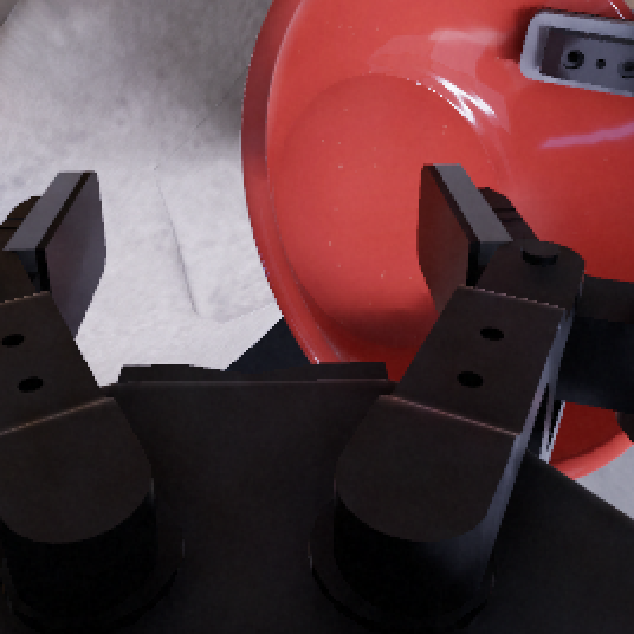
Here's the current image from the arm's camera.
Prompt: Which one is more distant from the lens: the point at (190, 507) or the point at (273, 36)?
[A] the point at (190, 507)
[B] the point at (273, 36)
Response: [B]

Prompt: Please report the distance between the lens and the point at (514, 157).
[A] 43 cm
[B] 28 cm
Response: [B]

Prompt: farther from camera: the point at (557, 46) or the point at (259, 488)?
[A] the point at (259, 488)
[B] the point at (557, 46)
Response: [B]

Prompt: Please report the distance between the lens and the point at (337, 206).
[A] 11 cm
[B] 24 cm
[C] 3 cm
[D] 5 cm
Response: [B]

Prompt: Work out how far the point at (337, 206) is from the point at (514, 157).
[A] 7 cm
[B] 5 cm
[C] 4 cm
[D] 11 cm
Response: [A]

